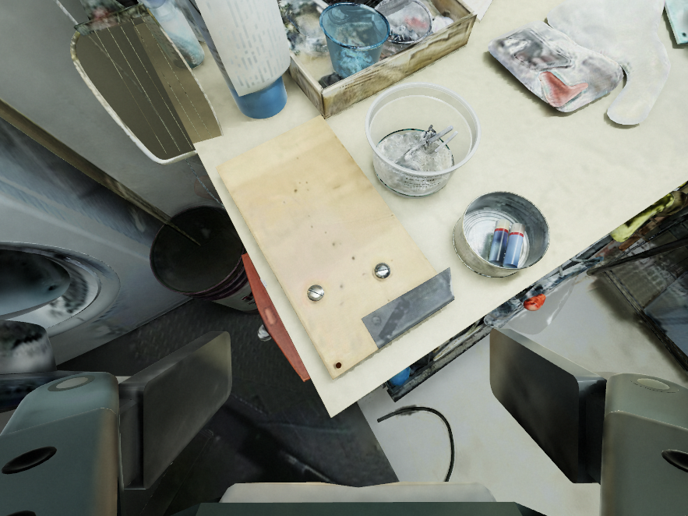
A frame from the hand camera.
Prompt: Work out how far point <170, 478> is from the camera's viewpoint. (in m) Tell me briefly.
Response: Point <170, 478> sits 0.974 metres from the camera.

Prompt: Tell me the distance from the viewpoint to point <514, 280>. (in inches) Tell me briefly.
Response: The distance from the camera to point <514, 280> is 11.4 inches.

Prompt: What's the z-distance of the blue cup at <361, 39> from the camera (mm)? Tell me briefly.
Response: The camera sees the blue cup at <361, 39> at a depth of 368 millimetres.

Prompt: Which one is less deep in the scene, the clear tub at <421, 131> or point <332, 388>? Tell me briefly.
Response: For the clear tub at <421, 131> versus point <332, 388>, closer to the camera is point <332, 388>.

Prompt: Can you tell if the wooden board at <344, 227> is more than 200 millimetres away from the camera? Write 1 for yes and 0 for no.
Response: 1

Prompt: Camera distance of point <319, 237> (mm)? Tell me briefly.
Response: Point <319, 237> sits 295 millimetres from the camera.

